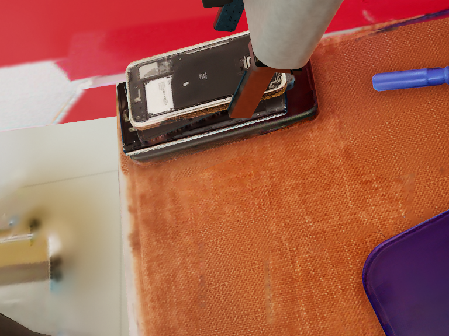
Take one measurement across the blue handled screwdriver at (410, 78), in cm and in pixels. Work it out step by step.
Real size ~ 1.5 cm
Edge pixels: (410, 70), (412, 87)
Size in the image = sqrt((412 - 410)**2 + (87 - 70)**2) = 17 px
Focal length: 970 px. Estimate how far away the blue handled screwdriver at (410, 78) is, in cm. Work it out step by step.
Depth = focal length * real size / size in the image = 970 * 1.5 / 17 = 85.6 cm
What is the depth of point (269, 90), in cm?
82.8
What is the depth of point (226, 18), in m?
0.852
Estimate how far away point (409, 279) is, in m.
0.753
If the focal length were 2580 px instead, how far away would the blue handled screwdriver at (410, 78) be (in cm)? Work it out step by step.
Depth = focal length * real size / size in the image = 2580 * 1.5 / 17 = 227.6 cm
